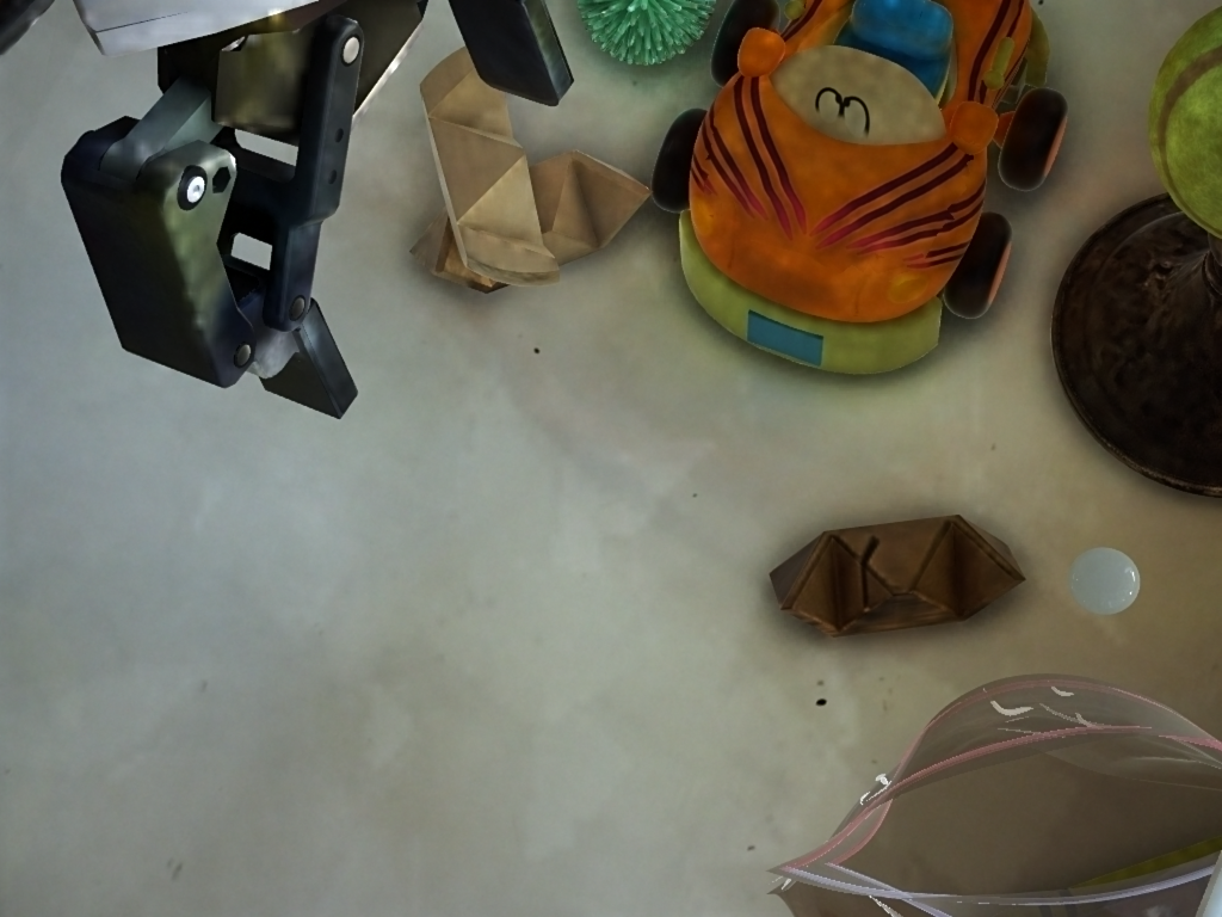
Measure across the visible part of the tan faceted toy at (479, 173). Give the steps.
True size ≈ 2.5 cm
Endpoints: (440, 185), (526, 160)
Size in pixels = √((526 − 440)² + (185 − 160)²) = 90 px
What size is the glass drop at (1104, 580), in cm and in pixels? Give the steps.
True size ≈ 1.9 cm
Endpoints: (1068, 580), (1139, 580)
Size in pixels = 1139 − 1068 = 71 px
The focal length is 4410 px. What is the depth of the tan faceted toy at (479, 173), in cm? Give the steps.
Distance = focal length × true size ÷ size in pixels = 4410 × 2.5 ÷ 90 = 122.5 cm
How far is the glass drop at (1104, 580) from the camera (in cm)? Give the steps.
Distance = focal length × true size ÷ size in pixels = 4410 × 1.9 ÷ 71 = 118.0 cm
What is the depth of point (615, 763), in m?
1.146
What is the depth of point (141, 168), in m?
0.872
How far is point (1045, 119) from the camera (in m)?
1.198
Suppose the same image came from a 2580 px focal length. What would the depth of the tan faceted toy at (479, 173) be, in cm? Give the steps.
Distance = focal length × true size ÷ size in pixels = 2580 × 2.5 ÷ 90 = 71.7 cm
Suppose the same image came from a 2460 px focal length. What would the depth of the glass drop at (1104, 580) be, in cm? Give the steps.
Distance = focal length × true size ÷ size in pixels = 2460 × 1.9 ÷ 71 = 65.8 cm
